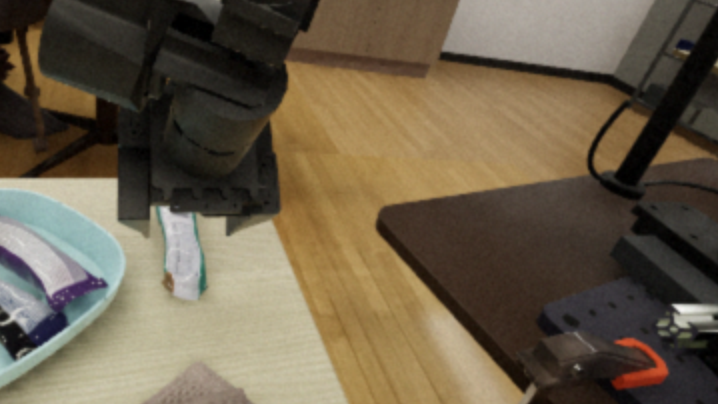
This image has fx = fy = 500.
Operator: Estimate the real-world distance between the snack bar at (187, 269) and the purple protein bar at (35, 271). Roughly is fine.
Robot: Roughly 11 cm.
Operator: How far is the purple protein bar at (35, 271) from where the picture was taken? Roughly is fine.
Robot: Roughly 34 cm.
Operator: Let me know the depth of the snack bar at (187, 269). Roughly is fine.
Robot: Roughly 41 cm.
Operator: Given 91 cm, is the spot at pixel (205, 229) nearer the camera than that? Yes or no?
Robot: Yes.
